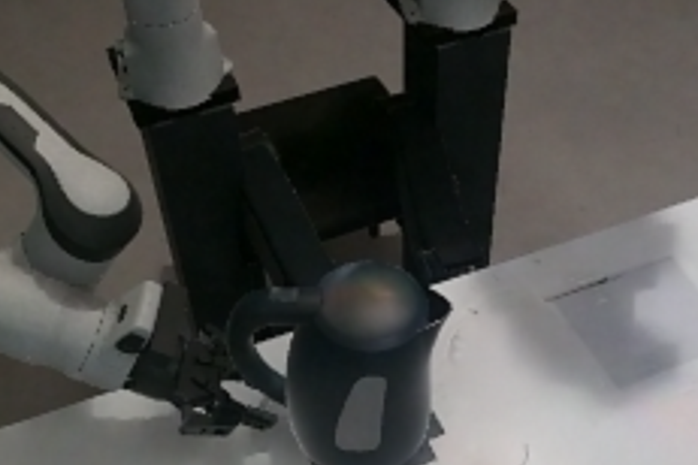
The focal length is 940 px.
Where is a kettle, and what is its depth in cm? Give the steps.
Position in the image: (367, 342)
Endpoints: (227, 341), (431, 383)
Apparent size = √((431 − 227)² + (383 − 341)²) = 208 px
Actual size ≈ 21.1 cm
Depth = focal length × actual size / apparent size = 940 × 21.1 / 208 = 95.4 cm
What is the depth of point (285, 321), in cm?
91.3
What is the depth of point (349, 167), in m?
1.81
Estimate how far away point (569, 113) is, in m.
2.64
